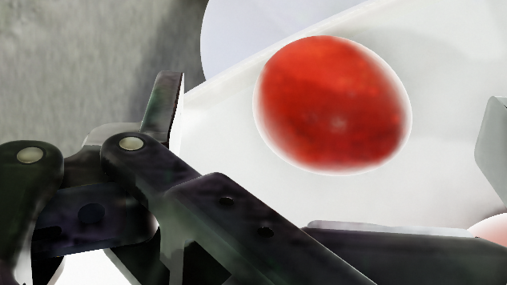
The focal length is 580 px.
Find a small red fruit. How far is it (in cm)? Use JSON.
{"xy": [331, 110], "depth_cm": 15.5}
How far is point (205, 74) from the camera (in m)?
1.346
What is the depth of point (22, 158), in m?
0.106
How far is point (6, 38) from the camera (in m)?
1.314
